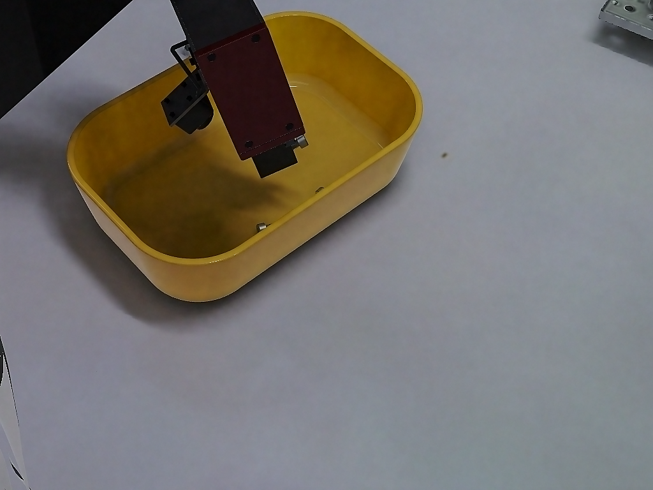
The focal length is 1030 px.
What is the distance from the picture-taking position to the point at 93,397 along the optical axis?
2.175 ft

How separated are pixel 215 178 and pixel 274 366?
166 millimetres

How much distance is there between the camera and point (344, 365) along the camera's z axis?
68.6cm

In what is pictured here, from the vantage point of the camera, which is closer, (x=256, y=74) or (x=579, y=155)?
(x=256, y=74)

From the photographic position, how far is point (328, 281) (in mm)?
727

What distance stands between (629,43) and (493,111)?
6.12 inches

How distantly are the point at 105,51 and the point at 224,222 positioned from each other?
212 millimetres

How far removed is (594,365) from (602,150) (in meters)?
0.201

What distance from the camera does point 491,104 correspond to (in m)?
0.841

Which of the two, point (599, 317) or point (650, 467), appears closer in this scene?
point (650, 467)

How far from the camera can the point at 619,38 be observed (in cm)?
89.8

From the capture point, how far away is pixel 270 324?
0.703 meters

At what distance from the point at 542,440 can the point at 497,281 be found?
126 mm

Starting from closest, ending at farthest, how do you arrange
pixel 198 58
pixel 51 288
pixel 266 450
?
pixel 198 58 → pixel 266 450 → pixel 51 288

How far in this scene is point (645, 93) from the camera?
0.858 metres

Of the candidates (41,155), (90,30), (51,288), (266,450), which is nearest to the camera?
(266,450)

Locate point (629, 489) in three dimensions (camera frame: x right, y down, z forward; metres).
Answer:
(0.189, 0.152, 0.641)

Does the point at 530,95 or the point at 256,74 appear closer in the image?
the point at 256,74

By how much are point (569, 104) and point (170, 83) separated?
326mm

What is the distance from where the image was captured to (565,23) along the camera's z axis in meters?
0.907

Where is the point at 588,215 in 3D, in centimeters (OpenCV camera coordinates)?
(19.7, -2.2, 77.5)

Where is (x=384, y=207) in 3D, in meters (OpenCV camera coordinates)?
(0.043, -0.028, 0.770)

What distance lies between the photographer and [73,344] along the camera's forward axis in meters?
0.686
